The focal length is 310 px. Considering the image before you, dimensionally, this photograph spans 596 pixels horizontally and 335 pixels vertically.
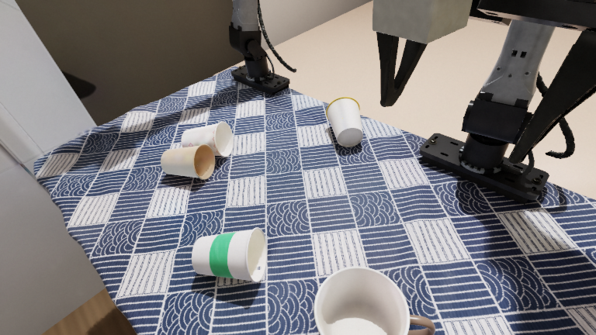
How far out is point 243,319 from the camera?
421mm

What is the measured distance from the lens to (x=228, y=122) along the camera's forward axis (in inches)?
30.99

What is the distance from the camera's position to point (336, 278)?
1.260ft

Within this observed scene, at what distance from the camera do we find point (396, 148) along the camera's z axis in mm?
642

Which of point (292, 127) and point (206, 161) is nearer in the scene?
point (206, 161)

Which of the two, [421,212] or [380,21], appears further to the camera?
[421,212]

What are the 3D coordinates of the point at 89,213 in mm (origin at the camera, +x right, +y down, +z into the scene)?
(-404, 89, 600)

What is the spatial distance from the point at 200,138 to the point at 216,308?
1.141 feet

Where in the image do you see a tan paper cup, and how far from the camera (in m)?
(200, 167), 0.660 m

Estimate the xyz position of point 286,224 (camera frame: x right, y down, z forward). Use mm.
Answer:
(-19, 98, 530)

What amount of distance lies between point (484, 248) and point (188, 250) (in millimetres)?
459

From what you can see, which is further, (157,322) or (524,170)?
(524,170)

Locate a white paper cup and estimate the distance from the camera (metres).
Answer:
(234, 262), 0.420 metres

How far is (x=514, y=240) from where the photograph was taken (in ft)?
1.514

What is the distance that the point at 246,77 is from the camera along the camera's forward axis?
0.907 meters

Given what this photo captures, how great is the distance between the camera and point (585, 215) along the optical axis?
0.478m

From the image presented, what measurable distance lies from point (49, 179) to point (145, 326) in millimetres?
467

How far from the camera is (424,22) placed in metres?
0.120

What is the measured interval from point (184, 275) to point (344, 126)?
39.8 centimetres
